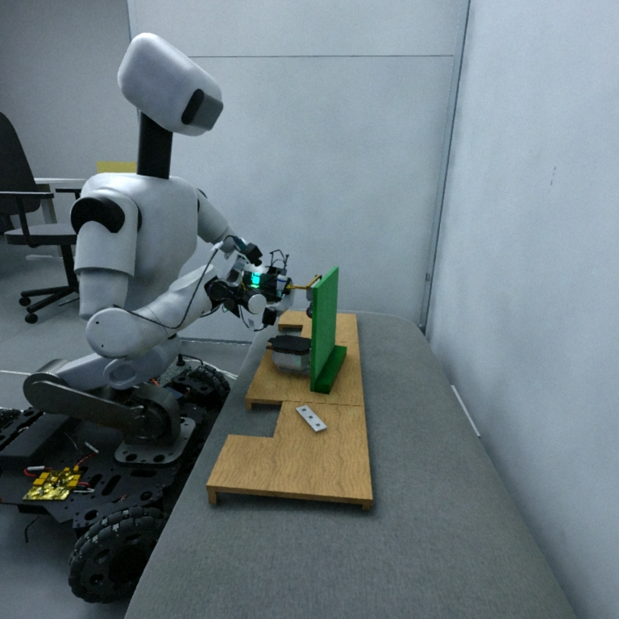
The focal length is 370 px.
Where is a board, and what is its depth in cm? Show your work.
Pixel: (304, 460)
Edges: (221, 451), (369, 457)
Size in the image = √((369 - 221)² + (457 - 451)²) = 148 px
Physical size ≈ 24.5 cm
Depth = focal length · physical size / size in the image = 370 · 24.5 / 148 = 61.2 cm
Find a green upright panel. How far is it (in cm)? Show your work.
Pixel: (323, 354)
Edges: (297, 374), (335, 266)
Size in the image = √((335 - 297)² + (374 - 266)²) = 114 px
Physical size ≈ 26.6 cm
Depth = focal length · physical size / size in the image = 370 · 26.6 / 114 = 86.3 cm
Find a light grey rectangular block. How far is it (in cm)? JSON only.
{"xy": [306, 415], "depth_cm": 70.1}
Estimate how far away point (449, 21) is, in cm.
123.9
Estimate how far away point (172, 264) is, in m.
0.80
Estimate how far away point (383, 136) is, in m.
1.37
